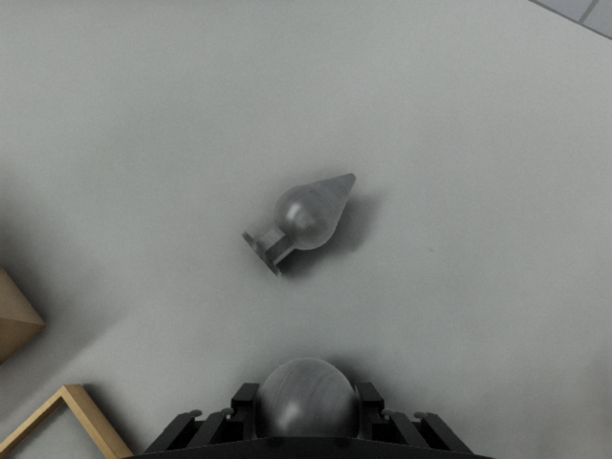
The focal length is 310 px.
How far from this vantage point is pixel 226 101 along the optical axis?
8.45 inches

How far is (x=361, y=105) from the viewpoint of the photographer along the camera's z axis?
213 millimetres

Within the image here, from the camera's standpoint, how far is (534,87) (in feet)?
0.723

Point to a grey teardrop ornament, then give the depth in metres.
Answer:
[300,225], 0.143 metres

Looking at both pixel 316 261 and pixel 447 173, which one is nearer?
pixel 316 261

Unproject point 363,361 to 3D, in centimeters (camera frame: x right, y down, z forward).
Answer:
(2.7, 6.2, 14.7)

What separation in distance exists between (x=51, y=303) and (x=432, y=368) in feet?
0.622

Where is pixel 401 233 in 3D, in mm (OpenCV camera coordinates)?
(53, 2, 174)

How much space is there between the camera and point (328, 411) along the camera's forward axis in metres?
0.104

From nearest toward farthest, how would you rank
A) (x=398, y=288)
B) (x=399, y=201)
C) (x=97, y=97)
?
(x=398, y=288)
(x=399, y=201)
(x=97, y=97)

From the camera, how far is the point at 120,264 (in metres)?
0.166

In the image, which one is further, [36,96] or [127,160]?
[36,96]

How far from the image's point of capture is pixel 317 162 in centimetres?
19.4

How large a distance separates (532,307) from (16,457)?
23.8 centimetres

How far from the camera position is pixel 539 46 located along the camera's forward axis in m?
0.238

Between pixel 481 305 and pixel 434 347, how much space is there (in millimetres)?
33

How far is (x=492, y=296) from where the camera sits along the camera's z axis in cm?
15.9

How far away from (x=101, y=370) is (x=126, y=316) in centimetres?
2.5
